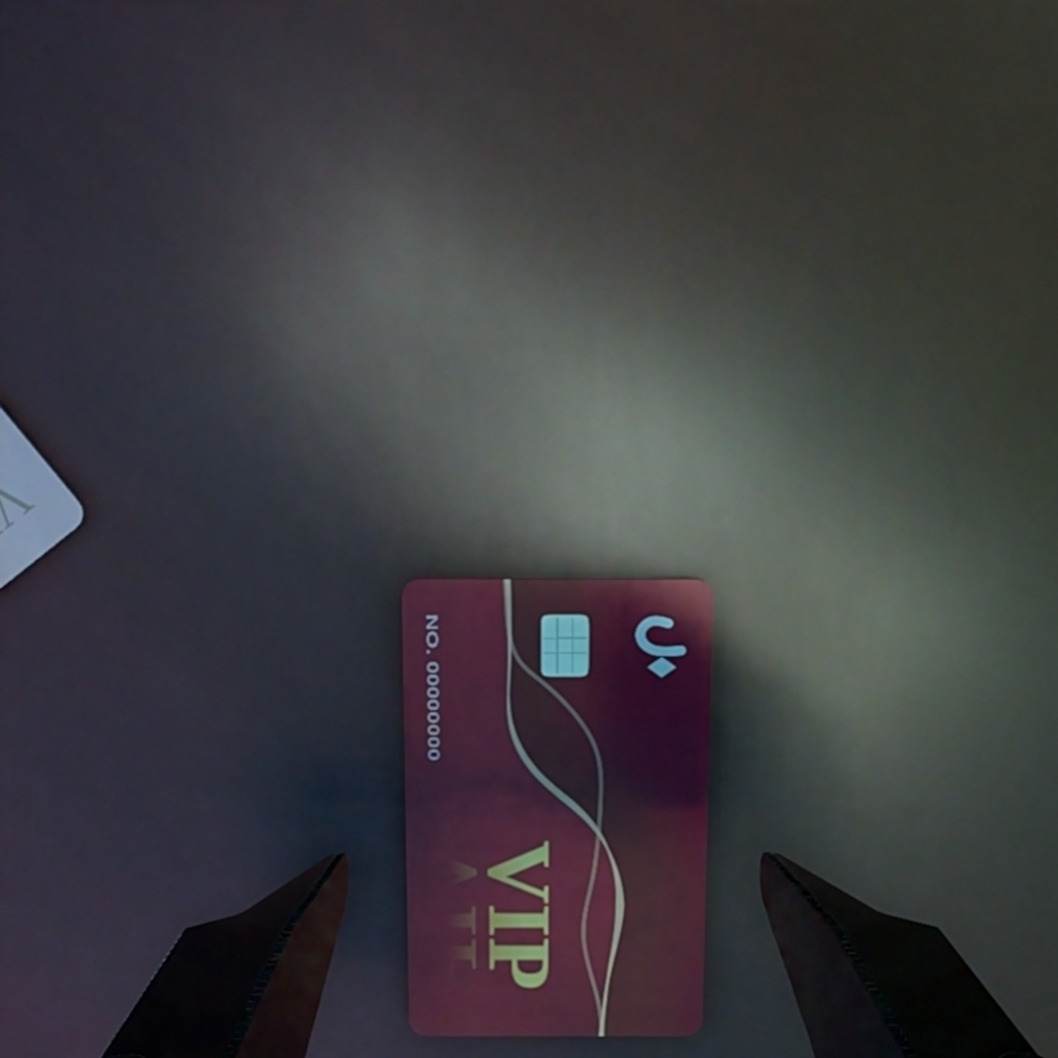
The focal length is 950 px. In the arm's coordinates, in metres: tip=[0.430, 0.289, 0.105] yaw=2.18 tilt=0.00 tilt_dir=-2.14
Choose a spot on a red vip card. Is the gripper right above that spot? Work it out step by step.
Red vip card: at (542, 724)
Going straight down, the gripper lands at: (551, 811)
Offset right in the image: about -0.002 m
Offset up in the image: about 0.016 m
Image right, in the arm's axes = (cos(yaw), sin(yaw)) = (cos(2.18), sin(2.18)) = (-0.572, 0.820)
Image up, in the arm's axes = (-sin(yaw), cos(yaw)) = (-0.820, -0.572)
Move = offset right * image right + offset up * image up = -0.002 * (-0.572, 0.820) + 0.016 * (-0.820, -0.572) = (-0.012, -0.011) m
Goal = tip + move = (0.430, 0.289) + (-0.012, -0.011) = (0.418, 0.278) m
Distance to move = sqrt((-0.012)^2 + (-0.011)^2) = 0.016 m
Lined up (within 0.02 m)? 0.016 < 0.02, so yes
